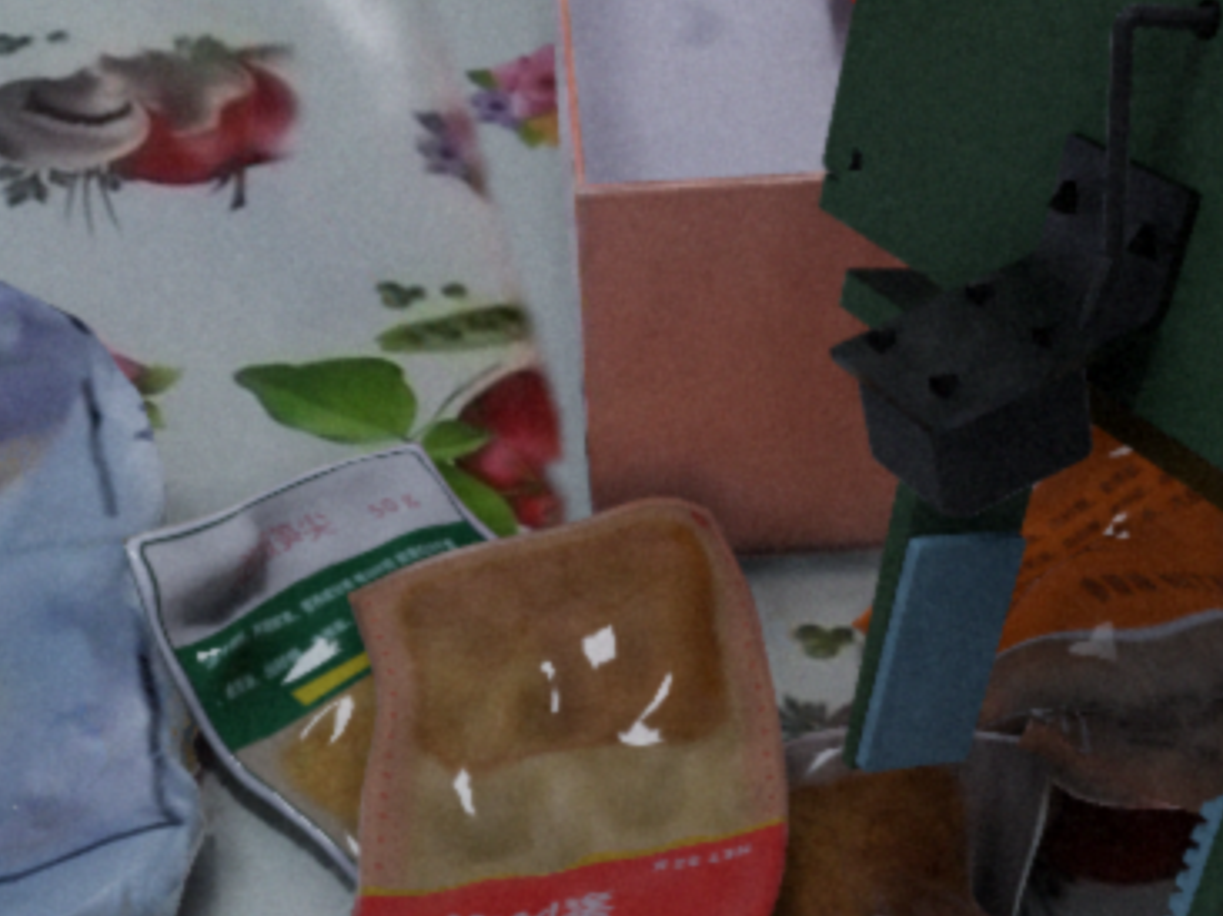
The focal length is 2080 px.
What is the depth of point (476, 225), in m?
0.594
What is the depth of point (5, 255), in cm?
57.8
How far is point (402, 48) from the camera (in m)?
0.652
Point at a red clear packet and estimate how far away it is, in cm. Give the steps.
Pixel: (499, 747)
Endpoints: (361, 795), (777, 703)
Size in the image = √((777 − 361)² + (795 − 703)²) = 426 px
Real size ≈ 9.0 cm
Depth = focal length × real size / size in the image = 2080 × 9.0 / 426 = 43.9 cm
